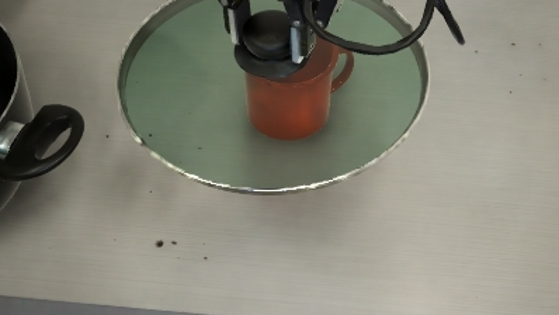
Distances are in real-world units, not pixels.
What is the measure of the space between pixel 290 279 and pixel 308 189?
0.502ft

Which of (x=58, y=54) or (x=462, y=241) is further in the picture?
(x=58, y=54)

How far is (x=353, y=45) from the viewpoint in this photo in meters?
0.541

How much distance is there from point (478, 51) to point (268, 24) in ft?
1.135

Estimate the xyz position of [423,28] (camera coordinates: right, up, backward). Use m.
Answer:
(0.079, 0.070, -0.538)

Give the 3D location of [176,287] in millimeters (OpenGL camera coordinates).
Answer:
(-85, -108, -826)

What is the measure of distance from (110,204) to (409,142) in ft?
0.925

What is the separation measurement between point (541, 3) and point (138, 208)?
1.624 ft

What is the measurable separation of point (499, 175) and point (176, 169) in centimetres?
33.5

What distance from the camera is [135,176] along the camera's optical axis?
2.971 feet

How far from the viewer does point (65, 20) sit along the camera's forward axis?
1.047 metres

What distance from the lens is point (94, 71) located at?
3.270 feet

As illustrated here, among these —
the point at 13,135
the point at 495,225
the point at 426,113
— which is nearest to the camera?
the point at 13,135

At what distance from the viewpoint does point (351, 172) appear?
27.80 inches

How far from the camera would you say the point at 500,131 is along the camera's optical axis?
94.0cm

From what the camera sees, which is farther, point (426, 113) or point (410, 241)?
point (426, 113)

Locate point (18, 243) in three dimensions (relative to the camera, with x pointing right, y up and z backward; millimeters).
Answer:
(-223, -74, -857)

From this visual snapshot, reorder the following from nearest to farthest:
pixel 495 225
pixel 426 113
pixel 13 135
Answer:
pixel 13 135 < pixel 495 225 < pixel 426 113

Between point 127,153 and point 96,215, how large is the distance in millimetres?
75

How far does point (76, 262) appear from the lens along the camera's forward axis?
844 mm

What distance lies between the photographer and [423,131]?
3.085 ft

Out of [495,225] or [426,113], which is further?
[426,113]

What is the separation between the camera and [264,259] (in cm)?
84.4
